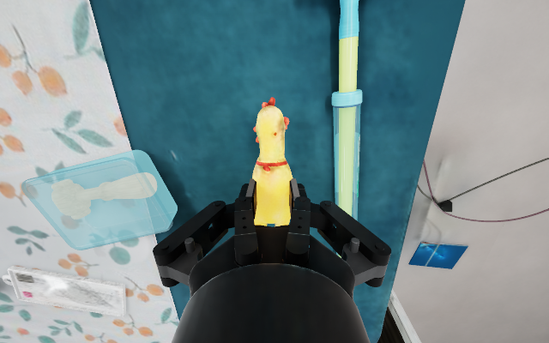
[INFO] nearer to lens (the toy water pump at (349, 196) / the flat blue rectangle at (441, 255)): The toy water pump
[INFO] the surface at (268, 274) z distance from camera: 7.3 centimeters
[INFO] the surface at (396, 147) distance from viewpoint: 26.2 centimeters
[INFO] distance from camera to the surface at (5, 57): 22.5 centimeters
